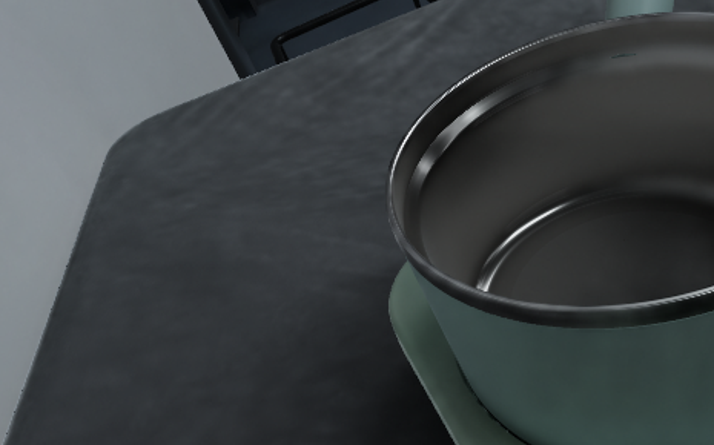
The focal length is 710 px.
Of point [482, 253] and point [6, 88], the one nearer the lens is point [482, 253].
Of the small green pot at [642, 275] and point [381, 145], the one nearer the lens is the small green pot at [642, 275].
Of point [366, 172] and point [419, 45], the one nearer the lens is point [366, 172].
